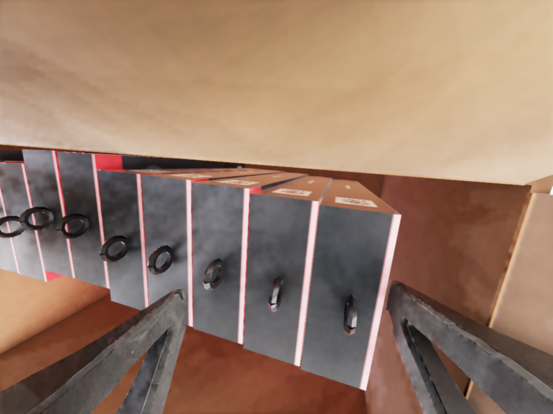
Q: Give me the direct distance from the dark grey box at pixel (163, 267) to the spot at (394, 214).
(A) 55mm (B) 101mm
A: B
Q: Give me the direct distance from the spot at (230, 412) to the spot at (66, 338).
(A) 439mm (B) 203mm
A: B
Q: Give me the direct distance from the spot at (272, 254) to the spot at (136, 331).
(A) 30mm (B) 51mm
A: B
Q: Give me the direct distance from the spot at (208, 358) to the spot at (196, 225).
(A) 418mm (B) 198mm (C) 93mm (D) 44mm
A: B
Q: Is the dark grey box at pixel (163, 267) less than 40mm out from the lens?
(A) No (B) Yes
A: A
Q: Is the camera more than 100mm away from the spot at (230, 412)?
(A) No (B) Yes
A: B
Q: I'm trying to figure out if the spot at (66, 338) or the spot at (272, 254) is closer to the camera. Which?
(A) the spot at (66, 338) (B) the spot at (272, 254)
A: B
